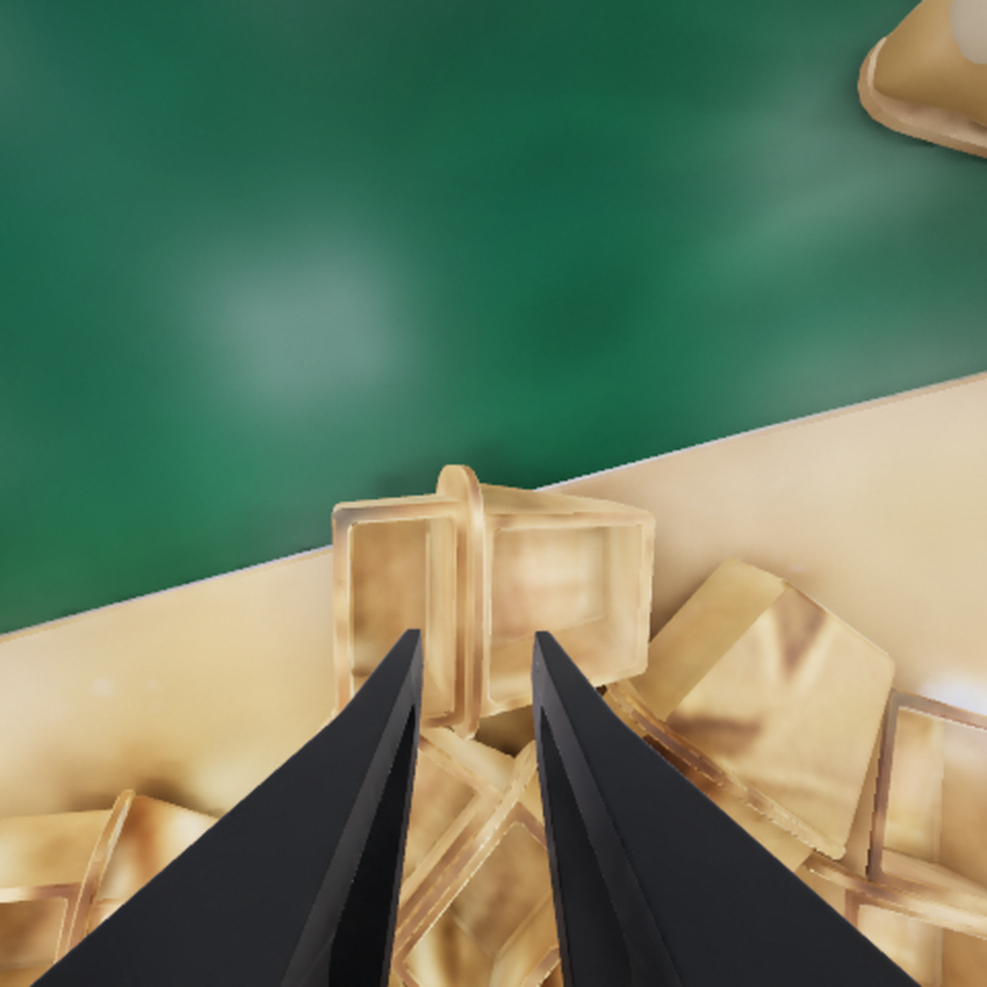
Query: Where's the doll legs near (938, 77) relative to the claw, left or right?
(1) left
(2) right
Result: (2)
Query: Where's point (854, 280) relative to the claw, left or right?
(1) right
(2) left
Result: (1)
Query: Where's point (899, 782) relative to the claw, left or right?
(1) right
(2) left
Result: (1)
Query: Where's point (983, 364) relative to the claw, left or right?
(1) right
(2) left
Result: (1)
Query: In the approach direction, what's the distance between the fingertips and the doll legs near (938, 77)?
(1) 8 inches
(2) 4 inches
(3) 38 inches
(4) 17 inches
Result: (2)
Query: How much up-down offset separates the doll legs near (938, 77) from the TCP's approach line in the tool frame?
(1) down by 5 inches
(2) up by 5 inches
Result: (2)
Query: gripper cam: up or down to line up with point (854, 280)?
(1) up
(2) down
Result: (1)
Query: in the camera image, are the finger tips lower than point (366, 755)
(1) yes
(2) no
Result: (2)
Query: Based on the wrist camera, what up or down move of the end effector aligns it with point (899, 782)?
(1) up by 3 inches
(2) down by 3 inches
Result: (2)
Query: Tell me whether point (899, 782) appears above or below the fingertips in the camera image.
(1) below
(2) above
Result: (1)
